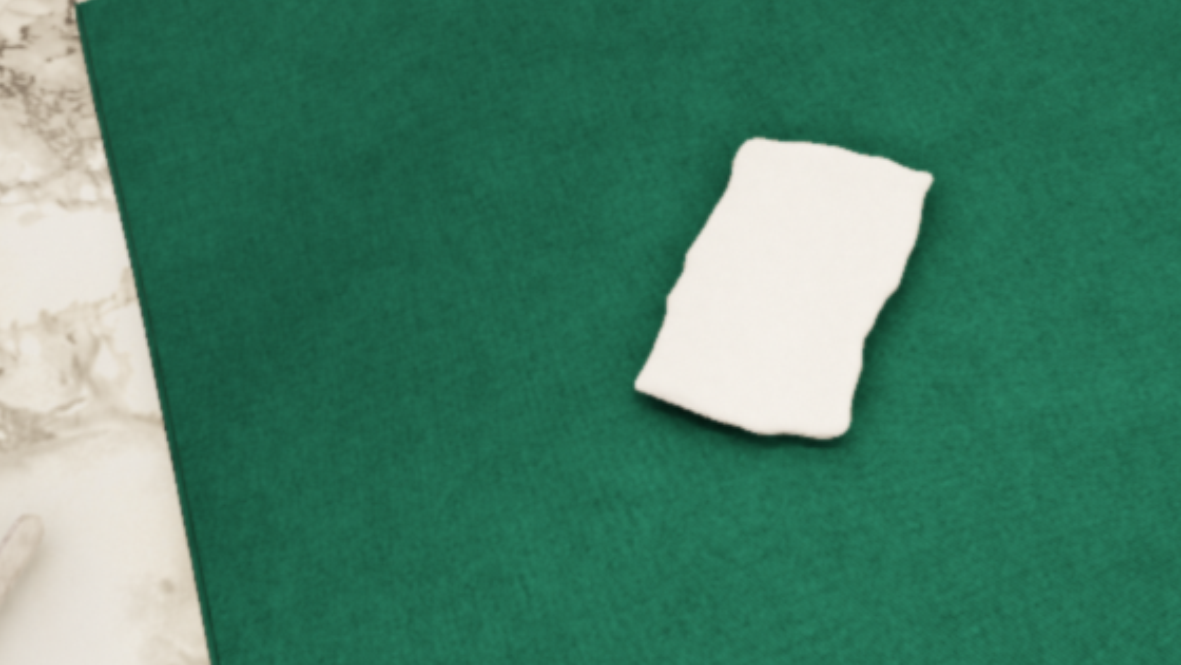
Side to side, the width of the white gauze @ [770, 264] is about 5 cm.
Along the camera's viewing axis, the white gauze @ [770, 264] is 38 cm out.
